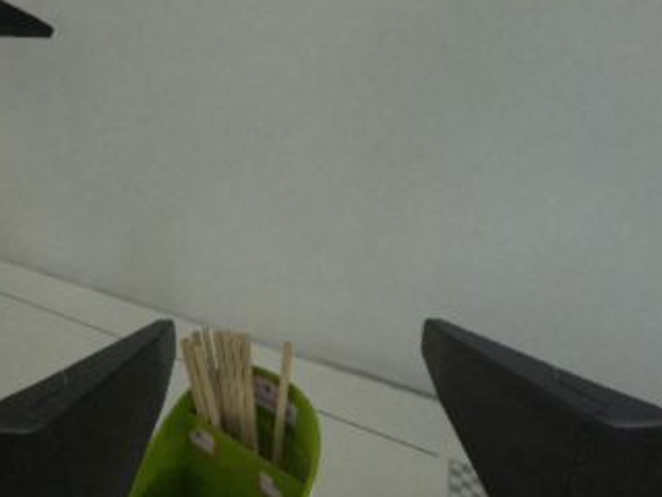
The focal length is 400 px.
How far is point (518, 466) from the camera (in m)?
0.073
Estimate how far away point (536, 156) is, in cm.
41.0
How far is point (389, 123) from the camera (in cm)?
45.6
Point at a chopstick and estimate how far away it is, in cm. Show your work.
Pixel: (203, 369)
Opposite edges: (197, 343), (217, 428)
Size in the image = sqrt((217 - 197)^2 + (428 - 343)^2) = 87 px
True size: about 6.4 cm
Depth = focal length * true size / size in the image = 400 * 6.4 / 87 = 29.4 cm
